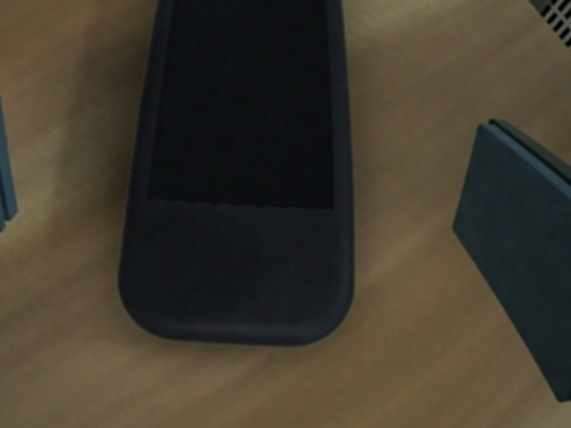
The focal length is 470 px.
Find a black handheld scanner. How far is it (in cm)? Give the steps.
Pixel: (212, 179)
Edges: (137, 116), (351, 127)
Apparent size = sqrt((351 - 137)**2 + (127 - 116)**2) = 214 px
Actual size ~ 5.9 cm
Depth = focal length * actual size / apparent size = 470 * 5.9 / 214 = 13.0 cm
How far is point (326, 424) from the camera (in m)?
0.124
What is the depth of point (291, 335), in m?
0.110
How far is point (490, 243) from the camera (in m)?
0.072
